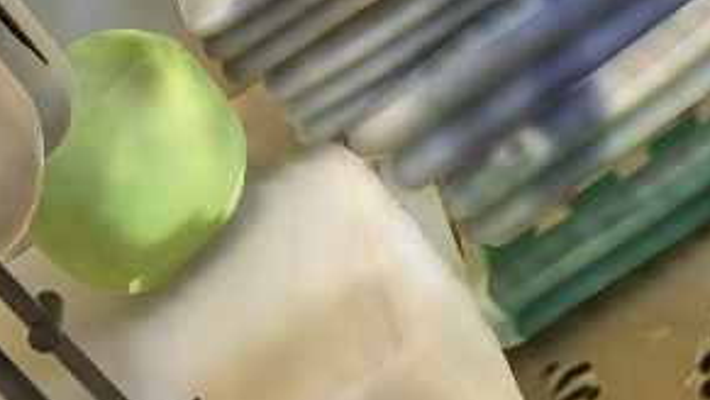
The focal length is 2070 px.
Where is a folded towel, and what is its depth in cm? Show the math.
Pixel: (591, 108)
Edge pixels: (641, 36), (690, 105)
Span in the image = sqrt((690 - 641)^2 + (105 - 36)^2) = 85 px
Physical span ≈ 2.5 cm
Depth = focal length * physical span / span in the image = 2070 * 2.5 / 85 = 60.9 cm
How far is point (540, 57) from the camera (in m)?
0.60
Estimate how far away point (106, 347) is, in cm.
58.5
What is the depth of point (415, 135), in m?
0.61
